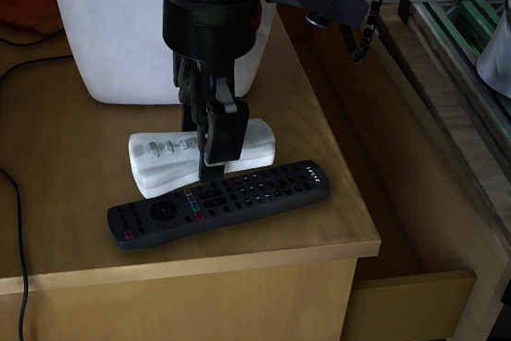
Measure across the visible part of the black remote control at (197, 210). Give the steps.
Real span ≈ 21.6 cm
Endpoints: (109, 233), (328, 178)
Apparent span = sqrt((328 - 109)^2 + (233 - 178)^2) = 226 px
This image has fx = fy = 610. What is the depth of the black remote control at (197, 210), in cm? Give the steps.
Depth = focal length * real span / apparent span = 610 * 21.6 / 226 = 58.3 cm
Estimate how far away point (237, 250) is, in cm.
55.8
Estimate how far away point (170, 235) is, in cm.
55.0
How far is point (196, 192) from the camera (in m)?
0.583
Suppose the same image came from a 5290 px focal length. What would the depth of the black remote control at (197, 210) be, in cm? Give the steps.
Depth = focal length * real span / apparent span = 5290 * 21.6 / 226 = 505.6 cm
